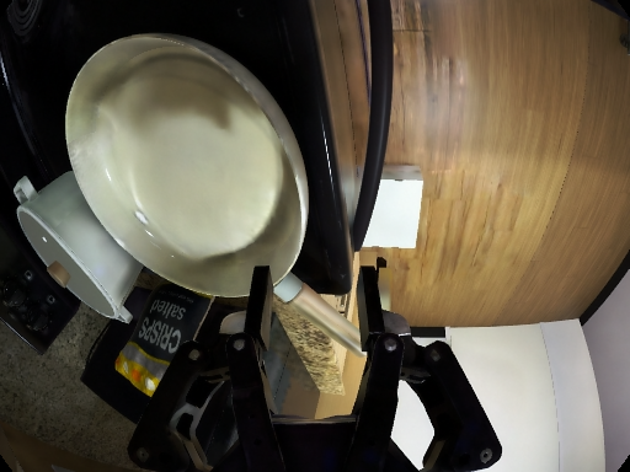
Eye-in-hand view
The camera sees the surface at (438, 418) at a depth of 3.3 in.
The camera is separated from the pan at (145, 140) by 8.9 in.
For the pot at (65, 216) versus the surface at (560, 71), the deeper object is the surface at (560, 71).
